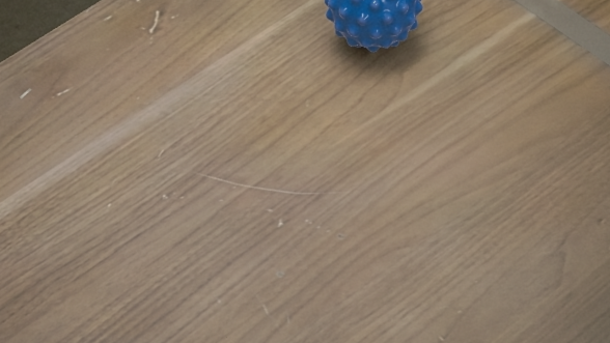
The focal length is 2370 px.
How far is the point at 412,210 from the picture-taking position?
1416 millimetres

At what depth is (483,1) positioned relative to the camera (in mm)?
1538

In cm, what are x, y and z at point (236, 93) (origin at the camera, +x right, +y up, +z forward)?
(-4.3, 4.9, 148.9)

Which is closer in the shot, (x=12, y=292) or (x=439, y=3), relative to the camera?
(x=12, y=292)

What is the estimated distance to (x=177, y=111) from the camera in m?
1.480

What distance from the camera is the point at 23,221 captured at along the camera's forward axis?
1422 millimetres

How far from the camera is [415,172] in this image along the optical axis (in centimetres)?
143.7

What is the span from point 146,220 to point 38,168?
0.268ft

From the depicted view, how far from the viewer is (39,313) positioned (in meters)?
1.372

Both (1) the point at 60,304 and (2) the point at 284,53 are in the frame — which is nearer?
(1) the point at 60,304

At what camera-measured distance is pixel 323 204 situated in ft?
4.665

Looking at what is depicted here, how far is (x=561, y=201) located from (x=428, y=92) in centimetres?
12.1

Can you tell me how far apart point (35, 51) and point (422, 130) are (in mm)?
258

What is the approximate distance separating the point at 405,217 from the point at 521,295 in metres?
0.091

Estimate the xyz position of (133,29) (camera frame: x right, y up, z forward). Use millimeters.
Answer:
(-111, 92, 1532)

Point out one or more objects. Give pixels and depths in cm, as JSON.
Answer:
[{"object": "blue spiky ball", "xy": [361, 1], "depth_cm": 146.8}]

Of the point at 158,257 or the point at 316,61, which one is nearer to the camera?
the point at 158,257

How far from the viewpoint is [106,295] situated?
4.526 ft
